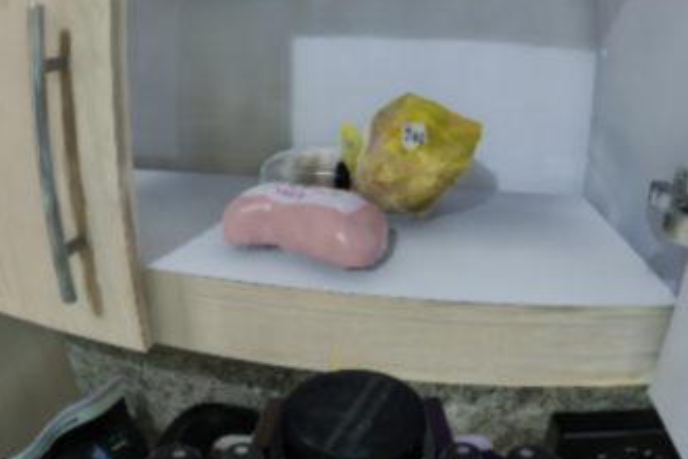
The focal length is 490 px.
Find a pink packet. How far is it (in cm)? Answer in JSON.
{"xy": [356, 235], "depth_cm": 33.7}
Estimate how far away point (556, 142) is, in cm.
53.6
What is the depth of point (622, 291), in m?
0.31
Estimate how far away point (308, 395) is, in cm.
17.4
